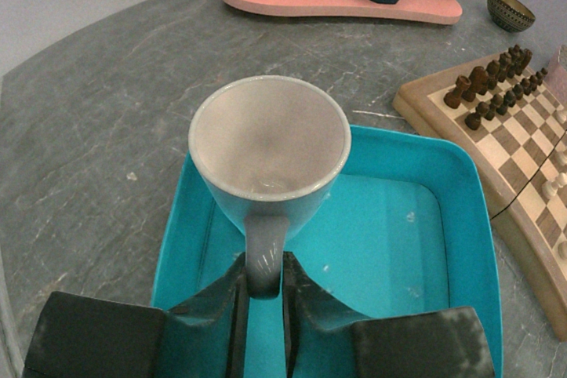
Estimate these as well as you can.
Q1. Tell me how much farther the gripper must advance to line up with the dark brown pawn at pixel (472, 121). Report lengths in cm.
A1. about 11.9 cm

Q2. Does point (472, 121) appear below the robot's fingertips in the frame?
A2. no

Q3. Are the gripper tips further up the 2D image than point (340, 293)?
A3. yes

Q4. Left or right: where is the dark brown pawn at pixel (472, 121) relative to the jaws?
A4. right

